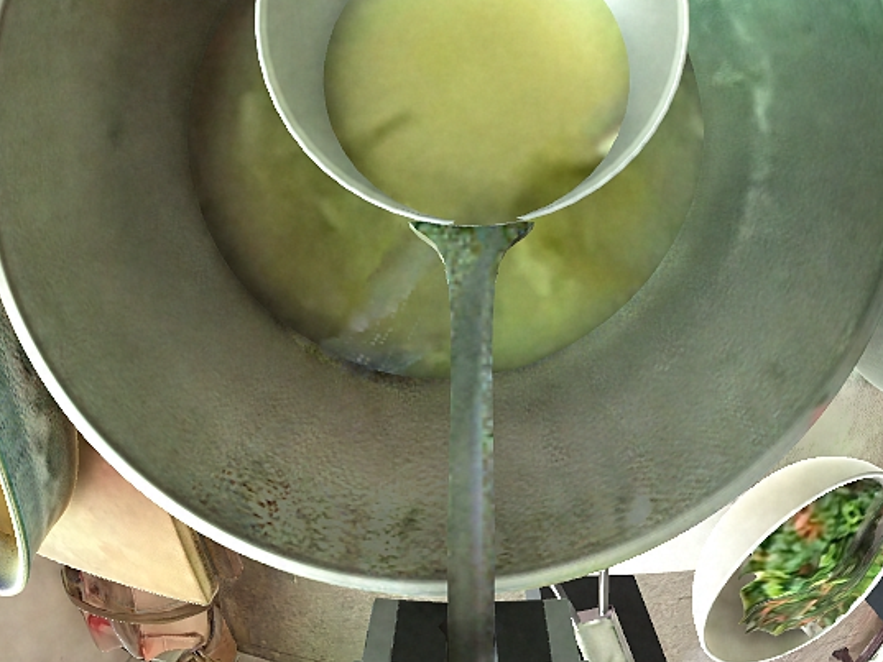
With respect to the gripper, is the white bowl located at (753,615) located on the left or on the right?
right
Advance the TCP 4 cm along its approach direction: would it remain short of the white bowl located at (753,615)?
yes
